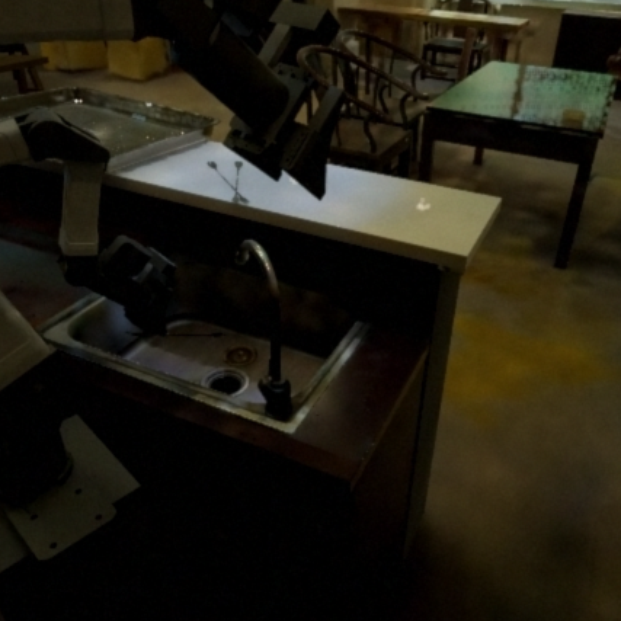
How far is it from the faucet spout located at <277, 345> over to the point at <413, 534>? Answer in cm.
Answer: The Euclidean distance from the faucet spout located at <277, 345> to the point at <413, 534> measures 99 cm.
Which of the faucet spout located at <277, 345> and the point at <354, 237> is the camera farther from?
Answer: Measured from the camera, the farther of the faucet spout located at <277, 345> and the point at <354, 237> is the point at <354, 237>.
From where this photo was taken, how far away is the point at <413, 534>? Answer in cm.
Answer: The point at <413, 534> has a depth from the camera of 168 cm.
The point at <508, 503> is further than the point at <434, 290> by how much? Answer in cm.
Answer: Along the optical axis, the point at <508, 503> is offset behind the point at <434, 290> by 66 cm.
Estimate the extra distance from the camera to the point at <495, 313> compared with the point at <195, 217>. Answer in cm.
Answer: The distance from the camera to the point at <495, 313> exceeds that to the point at <195, 217> by 118 cm.
